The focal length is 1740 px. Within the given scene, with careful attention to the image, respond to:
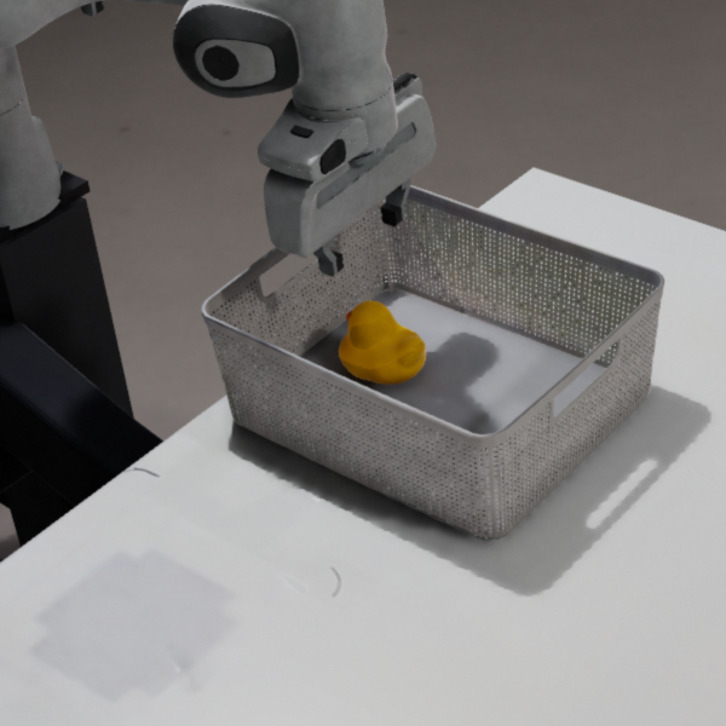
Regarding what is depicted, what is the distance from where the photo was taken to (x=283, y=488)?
1.558 meters

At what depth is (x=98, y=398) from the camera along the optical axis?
6.616ft

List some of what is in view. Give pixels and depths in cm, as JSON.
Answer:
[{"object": "yellow duck toy", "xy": [401, 352], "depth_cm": 163.5}, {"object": "grey container", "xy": [512, 399], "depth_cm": 162.4}]

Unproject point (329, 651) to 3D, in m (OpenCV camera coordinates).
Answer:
(-0.027, 0.231, 1.390)

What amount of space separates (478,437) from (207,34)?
401 millimetres

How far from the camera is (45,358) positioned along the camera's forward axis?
2.074 meters

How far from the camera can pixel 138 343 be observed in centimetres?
308.7

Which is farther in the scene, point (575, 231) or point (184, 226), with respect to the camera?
point (184, 226)

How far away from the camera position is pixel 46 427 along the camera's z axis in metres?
1.999

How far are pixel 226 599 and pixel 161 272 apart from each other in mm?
1870

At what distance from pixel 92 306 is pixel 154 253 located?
1.115 meters

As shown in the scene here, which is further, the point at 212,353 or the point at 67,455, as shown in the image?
the point at 212,353

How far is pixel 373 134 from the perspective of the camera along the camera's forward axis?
1.501 meters

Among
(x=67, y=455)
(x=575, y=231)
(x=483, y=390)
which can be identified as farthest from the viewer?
(x=67, y=455)

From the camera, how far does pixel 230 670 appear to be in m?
1.383

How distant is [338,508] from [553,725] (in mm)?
312

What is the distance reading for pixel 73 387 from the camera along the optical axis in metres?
2.032

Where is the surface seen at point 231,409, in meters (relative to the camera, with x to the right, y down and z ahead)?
(-0.123, 0.044, 1.632)
